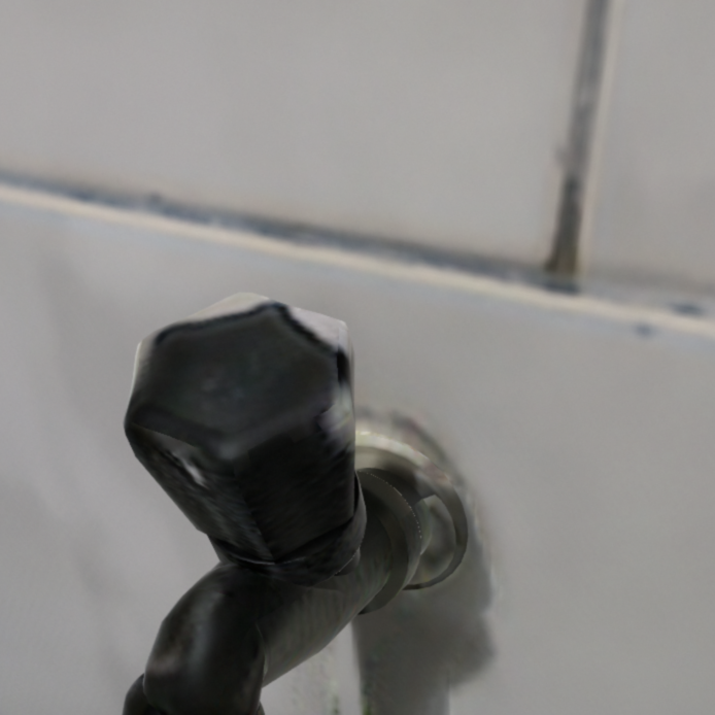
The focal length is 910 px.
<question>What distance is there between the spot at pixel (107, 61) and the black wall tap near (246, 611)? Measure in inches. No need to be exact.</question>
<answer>Approx. 4in.</answer>
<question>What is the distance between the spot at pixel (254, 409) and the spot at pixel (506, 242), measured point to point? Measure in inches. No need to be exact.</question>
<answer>Approx. 2in.</answer>
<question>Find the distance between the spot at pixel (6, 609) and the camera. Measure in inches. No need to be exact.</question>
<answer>Approx. 10in.</answer>
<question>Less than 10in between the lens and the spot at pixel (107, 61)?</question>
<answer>Yes.</answer>
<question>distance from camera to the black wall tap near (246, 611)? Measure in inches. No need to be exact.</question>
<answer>Approx. 5in.</answer>
